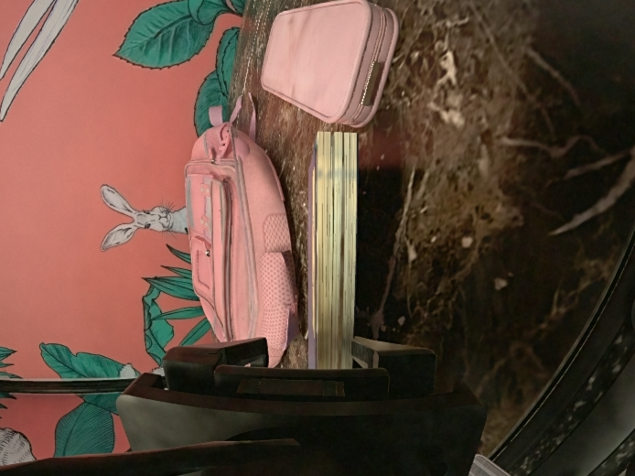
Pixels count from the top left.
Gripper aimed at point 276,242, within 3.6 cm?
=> no
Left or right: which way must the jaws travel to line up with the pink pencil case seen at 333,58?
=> right
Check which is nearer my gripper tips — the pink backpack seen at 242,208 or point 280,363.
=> the pink backpack seen at 242,208
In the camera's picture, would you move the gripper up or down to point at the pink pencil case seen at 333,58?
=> up
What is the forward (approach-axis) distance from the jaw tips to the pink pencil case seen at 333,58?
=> approx. 4.9 cm
